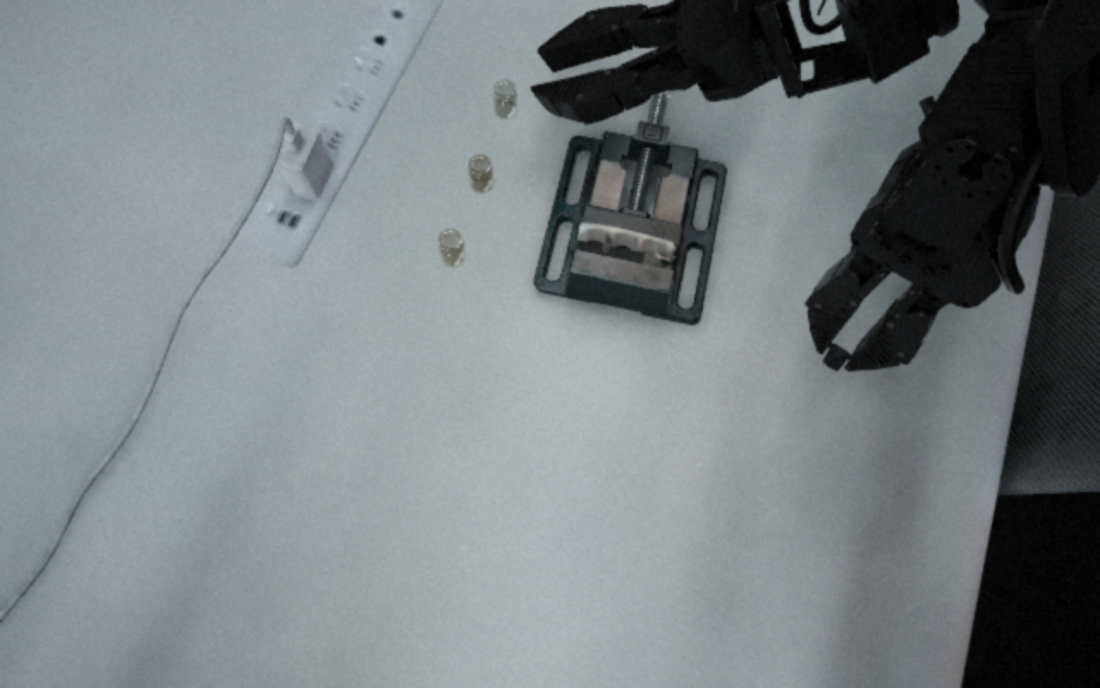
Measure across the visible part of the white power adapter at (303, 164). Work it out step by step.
Physical size ≈ 5.6 cm
Endpoints: (293, 190), (319, 129)
Apparent size = sqrt((319 - 293)^2 + (190 - 129)^2) = 66 px
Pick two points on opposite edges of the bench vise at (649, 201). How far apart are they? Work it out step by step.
Physical size ≈ 13.7 cm
Endpoints: (558, 182), (720, 217)
Apparent size = sqrt((720 - 558)^2 + (217 - 182)^2) = 166 px
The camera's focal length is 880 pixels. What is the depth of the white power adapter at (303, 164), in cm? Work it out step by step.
Distance = focal length * physical size / apparent size = 880 * 5.6 / 66 = 74.7 cm
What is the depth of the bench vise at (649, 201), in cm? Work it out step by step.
Distance = focal length * physical size / apparent size = 880 * 13.7 / 166 = 72.6 cm
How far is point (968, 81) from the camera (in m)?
0.39
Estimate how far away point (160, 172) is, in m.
0.75
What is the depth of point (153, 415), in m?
0.67
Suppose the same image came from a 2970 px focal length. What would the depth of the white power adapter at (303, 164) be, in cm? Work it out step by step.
Distance = focal length * physical size / apparent size = 2970 * 5.6 / 66 = 252.0 cm
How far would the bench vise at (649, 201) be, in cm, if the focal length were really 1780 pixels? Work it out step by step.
Distance = focal length * physical size / apparent size = 1780 * 13.7 / 166 = 146.9 cm
